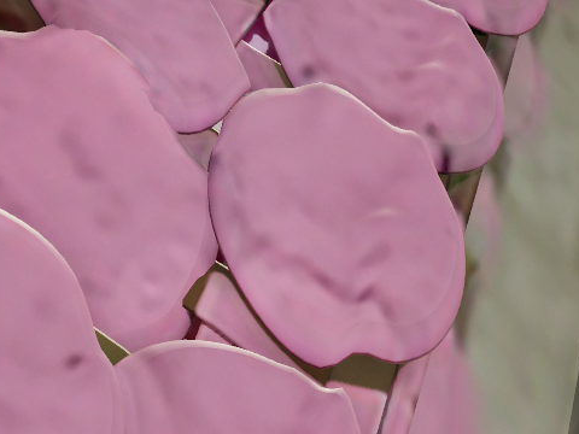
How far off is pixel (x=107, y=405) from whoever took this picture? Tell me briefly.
Maybe 340 millimetres.
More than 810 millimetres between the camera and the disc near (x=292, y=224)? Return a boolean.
false
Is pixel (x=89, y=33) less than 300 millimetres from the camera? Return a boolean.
false
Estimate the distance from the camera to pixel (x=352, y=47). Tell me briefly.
Close to 466 millimetres.
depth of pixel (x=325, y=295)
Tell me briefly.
About 404 millimetres from the camera.
